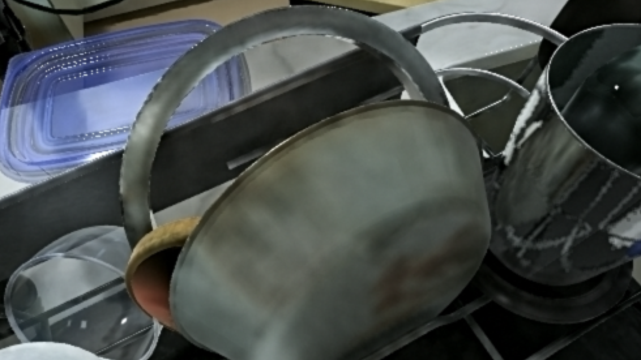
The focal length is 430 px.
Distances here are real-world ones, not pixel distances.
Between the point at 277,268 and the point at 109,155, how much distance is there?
0.096 meters

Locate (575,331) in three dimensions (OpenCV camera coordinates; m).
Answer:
(0.112, 0.067, 0.204)

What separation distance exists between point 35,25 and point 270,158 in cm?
141.2

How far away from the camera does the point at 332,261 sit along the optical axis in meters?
0.123

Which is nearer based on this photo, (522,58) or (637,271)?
(522,58)

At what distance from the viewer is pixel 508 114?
1.547ft

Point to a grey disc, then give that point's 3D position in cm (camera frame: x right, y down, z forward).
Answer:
(366, 187), at (1.3, 0.2, 12.6)

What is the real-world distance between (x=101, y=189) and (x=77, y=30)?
5.514ft

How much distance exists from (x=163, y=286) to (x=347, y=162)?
0.083 metres

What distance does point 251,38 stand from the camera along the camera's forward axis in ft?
0.512

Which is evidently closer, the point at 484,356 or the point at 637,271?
the point at 484,356

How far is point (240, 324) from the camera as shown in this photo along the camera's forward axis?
0.435ft

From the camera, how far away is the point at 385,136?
132 mm

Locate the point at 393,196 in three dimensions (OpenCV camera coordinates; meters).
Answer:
(0.021, 0.005, 0.127)

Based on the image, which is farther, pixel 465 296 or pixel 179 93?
pixel 465 296

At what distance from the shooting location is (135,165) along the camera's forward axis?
157 millimetres

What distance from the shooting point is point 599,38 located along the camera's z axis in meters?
0.158

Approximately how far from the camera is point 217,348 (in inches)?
6.01
